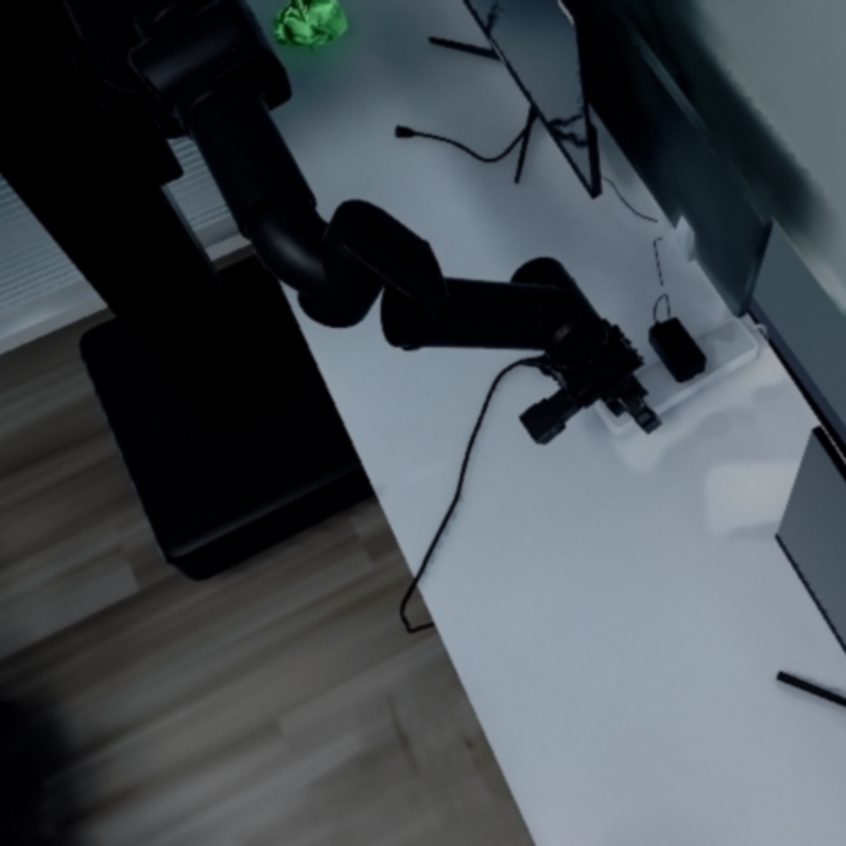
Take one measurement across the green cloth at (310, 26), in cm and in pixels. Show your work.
Actual span ≈ 12.4 cm
Edge pixels: (273, 26), (346, 26)
Apparent span = 346 - 273 = 73 px
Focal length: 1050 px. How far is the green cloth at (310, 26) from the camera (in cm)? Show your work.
Distance from the camera = focal length · actual span / apparent span = 1050 · 12.4 / 73 = 178.4 cm
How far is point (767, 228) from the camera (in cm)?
133.7
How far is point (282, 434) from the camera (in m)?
2.06
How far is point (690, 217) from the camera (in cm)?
154.4
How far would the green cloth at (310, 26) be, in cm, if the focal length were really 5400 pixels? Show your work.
Distance from the camera = focal length · actual span / apparent span = 5400 · 12.4 / 73 = 917.3 cm
